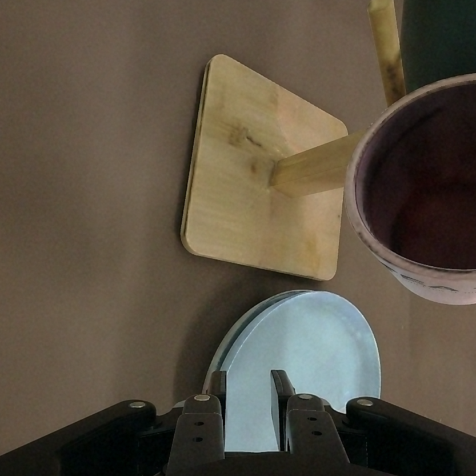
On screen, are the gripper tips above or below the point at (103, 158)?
below
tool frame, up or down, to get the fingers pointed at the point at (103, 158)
up
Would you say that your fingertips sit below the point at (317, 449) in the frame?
no
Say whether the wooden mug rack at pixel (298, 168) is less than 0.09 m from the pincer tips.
no
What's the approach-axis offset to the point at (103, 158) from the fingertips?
6.1 cm
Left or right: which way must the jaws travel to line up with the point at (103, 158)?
left
